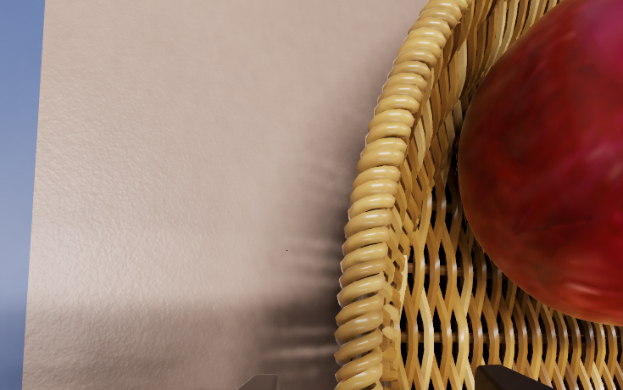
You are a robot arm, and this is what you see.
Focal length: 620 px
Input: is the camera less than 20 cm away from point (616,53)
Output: yep
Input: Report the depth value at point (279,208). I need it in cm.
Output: I'd estimate 14.8 cm.
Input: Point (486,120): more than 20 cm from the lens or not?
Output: nope
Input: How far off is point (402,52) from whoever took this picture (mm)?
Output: It's 115 mm away.
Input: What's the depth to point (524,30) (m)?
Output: Its depth is about 0.167 m.
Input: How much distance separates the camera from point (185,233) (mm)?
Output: Depth: 135 mm.
